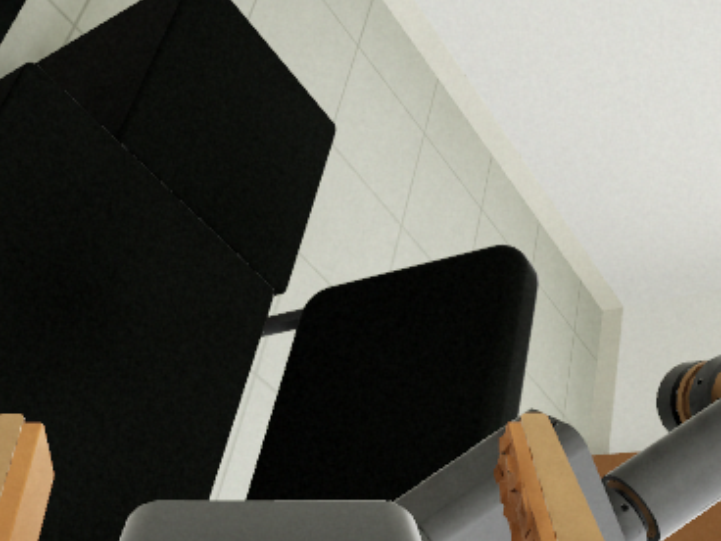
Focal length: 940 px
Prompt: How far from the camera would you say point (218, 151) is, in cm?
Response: 125.0 cm

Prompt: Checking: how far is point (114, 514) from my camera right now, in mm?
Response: 981 mm

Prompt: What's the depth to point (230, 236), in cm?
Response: 123.4 cm

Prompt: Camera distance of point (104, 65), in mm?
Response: 1292 mm

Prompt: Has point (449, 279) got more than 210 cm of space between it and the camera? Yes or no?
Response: no

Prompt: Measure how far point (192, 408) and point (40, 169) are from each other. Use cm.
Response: 32.9 cm

